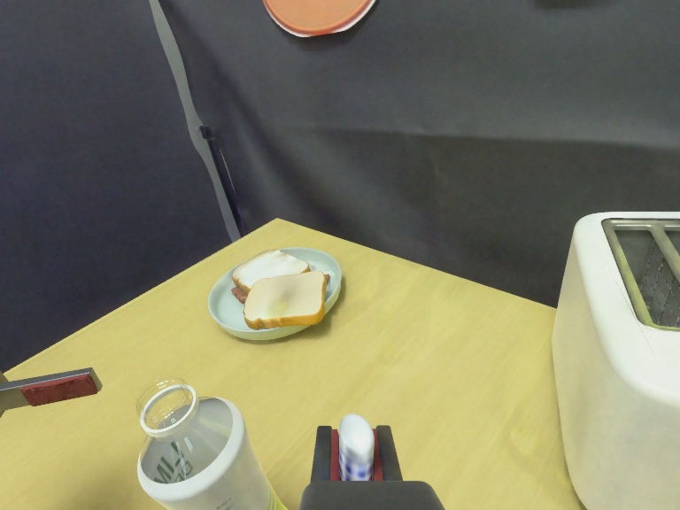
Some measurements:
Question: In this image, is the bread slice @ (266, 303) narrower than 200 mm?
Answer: yes

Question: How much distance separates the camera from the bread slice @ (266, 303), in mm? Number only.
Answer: 522

